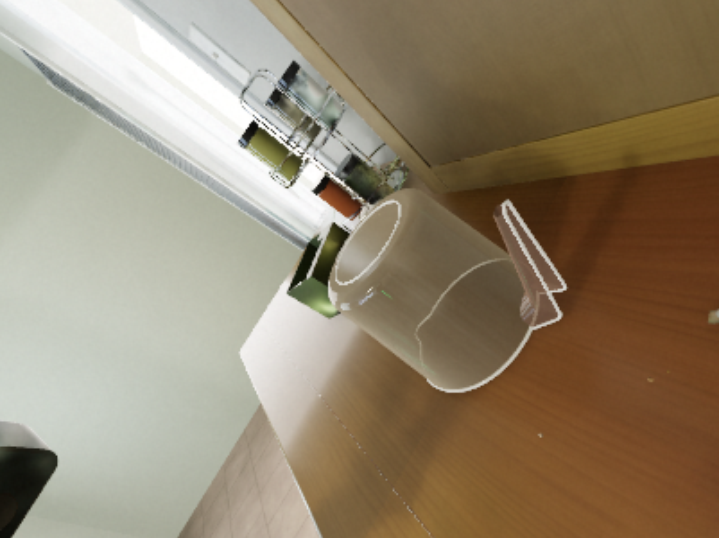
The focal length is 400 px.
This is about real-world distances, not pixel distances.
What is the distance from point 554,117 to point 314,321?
46.1 centimetres

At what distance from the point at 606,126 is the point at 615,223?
0.225ft

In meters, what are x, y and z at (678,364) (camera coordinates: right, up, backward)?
(0.169, -0.051, -0.184)

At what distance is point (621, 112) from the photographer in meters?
0.259

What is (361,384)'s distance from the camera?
16.97 inches

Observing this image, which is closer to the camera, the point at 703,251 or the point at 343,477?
the point at 703,251

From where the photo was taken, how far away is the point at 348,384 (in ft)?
1.487

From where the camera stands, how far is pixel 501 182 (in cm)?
41.7

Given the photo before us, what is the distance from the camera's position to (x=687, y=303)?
0.647ft

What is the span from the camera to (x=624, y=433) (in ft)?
0.612

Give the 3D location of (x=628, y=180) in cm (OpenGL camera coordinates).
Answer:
(20.5, 6.5, -28.3)

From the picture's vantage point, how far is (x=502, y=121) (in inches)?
13.60

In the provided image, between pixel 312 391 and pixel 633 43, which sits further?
pixel 312 391

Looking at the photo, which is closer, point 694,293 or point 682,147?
point 694,293

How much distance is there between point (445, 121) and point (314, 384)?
35.2cm

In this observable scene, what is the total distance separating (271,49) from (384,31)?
448 millimetres

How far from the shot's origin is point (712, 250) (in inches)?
7.98

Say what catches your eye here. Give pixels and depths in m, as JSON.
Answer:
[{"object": "translucent container", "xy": [463, 289], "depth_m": 0.260}, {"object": "wire spice rack", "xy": [389, 180], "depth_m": 0.724}]
